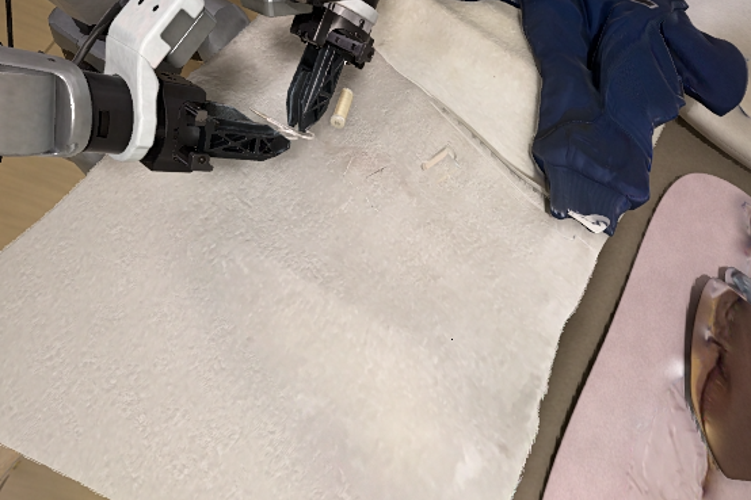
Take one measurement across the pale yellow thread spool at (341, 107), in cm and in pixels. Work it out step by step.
Physical span ≈ 5.3 cm
Edges: (335, 127), (348, 89)
Span in the image = sqrt((348 - 335)^2 + (127 - 89)^2) = 40 px
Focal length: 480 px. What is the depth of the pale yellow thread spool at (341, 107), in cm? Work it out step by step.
Depth = focal length * physical span / span in the image = 480 * 5.3 / 40 = 63.6 cm
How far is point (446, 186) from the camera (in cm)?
63.2
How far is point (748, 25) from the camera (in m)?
1.136
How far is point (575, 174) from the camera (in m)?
0.668
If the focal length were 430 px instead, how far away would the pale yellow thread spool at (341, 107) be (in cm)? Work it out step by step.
Depth = focal length * physical span / span in the image = 430 * 5.3 / 40 = 57.0 cm
